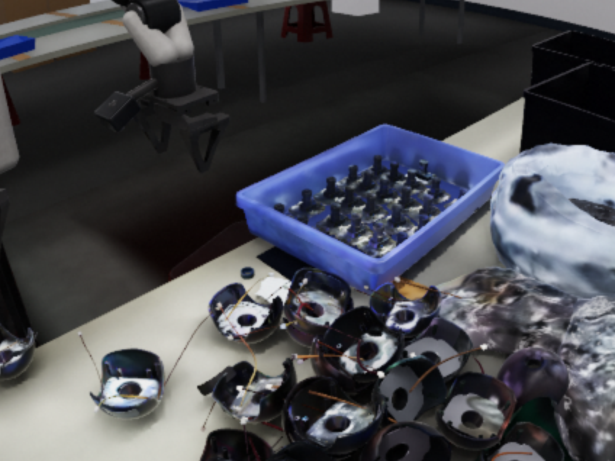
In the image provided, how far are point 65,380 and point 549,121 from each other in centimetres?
92.0

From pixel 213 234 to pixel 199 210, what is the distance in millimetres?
209

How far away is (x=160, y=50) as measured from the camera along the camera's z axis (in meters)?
0.596

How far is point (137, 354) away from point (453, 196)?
599mm

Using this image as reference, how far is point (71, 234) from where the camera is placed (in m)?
2.177

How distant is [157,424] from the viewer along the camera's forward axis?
51.5cm

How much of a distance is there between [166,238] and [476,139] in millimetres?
1416

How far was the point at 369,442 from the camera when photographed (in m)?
0.438

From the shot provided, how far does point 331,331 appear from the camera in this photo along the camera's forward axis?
0.568 meters

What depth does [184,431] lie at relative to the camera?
0.510 m

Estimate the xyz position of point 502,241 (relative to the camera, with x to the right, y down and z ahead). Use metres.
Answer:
(0.274, 0.016, 0.724)

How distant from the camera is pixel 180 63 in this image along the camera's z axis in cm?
61.0

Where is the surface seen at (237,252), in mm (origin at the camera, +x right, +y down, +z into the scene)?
(-102, 33, 778)

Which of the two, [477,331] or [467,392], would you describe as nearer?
[467,392]

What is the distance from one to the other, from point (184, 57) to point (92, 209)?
1.933 metres

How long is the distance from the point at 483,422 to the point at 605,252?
28.7 centimetres

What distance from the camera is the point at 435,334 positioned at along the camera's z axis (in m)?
0.602

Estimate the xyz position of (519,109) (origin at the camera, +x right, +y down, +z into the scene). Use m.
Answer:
(0.561, -0.309, 1.317)

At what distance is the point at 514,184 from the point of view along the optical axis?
2.423 ft
